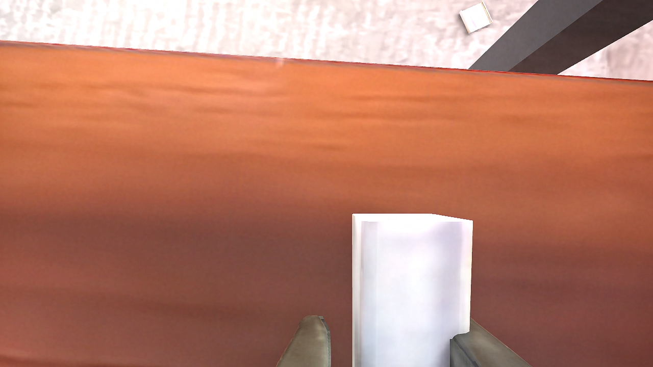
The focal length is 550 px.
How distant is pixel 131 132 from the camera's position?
16.0 centimetres

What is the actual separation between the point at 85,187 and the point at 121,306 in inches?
1.41

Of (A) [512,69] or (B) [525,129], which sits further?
(A) [512,69]

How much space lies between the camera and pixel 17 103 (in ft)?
0.53

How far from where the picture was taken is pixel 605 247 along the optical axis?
0.16 m

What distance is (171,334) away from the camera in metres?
0.16

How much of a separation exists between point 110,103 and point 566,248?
0.454 feet

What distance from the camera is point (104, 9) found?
1.07 metres

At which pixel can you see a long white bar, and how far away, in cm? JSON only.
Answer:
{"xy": [402, 264], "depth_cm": 7.9}

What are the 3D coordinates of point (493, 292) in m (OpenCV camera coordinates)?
(0.048, 0.032, 0.158)

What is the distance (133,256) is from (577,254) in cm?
12.8

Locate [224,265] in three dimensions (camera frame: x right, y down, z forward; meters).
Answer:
(-0.030, 0.024, 0.159)

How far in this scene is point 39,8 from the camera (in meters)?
1.07

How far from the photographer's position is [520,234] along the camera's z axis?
0.16 m

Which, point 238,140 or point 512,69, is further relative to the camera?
point 512,69

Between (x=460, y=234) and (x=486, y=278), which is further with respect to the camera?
(x=486, y=278)

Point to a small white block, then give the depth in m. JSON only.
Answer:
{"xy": [479, 12], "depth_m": 1.061}

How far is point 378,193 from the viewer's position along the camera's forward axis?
159 millimetres

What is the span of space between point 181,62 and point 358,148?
0.06 meters
